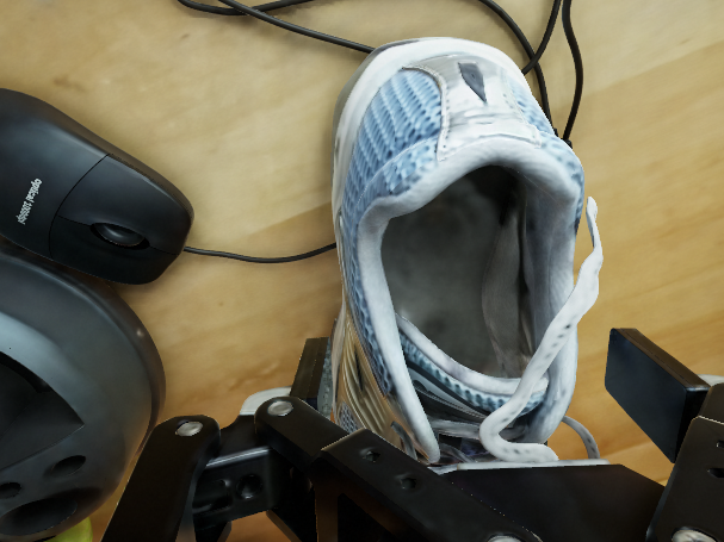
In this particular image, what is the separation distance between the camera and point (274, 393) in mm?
126

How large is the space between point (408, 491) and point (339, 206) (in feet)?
0.446

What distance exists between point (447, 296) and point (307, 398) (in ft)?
0.435

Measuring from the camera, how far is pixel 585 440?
0.164 meters

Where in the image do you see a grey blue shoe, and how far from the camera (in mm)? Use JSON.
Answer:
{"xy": [478, 170], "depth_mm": 195}

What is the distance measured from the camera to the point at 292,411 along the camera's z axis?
0.355ft

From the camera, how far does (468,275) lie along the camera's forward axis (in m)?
0.230

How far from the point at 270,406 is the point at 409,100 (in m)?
0.091

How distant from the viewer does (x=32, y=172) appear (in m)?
0.197

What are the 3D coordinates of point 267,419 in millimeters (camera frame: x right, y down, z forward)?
(-20, 32, 106)

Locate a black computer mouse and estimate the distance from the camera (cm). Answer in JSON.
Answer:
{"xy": [43, 173], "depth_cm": 19.8}

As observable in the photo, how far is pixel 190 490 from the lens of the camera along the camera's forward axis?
88mm

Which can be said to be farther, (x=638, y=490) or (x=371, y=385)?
(x=371, y=385)

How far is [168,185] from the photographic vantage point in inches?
8.80

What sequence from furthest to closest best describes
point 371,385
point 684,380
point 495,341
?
point 495,341
point 371,385
point 684,380

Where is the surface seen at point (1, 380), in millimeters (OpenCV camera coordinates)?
(-171, 52, 239)

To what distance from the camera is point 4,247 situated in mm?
234

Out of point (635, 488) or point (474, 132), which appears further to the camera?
point (474, 132)

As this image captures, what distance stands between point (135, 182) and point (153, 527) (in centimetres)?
16.5

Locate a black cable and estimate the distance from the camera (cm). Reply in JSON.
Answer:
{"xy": [284, 2], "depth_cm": 19.3}
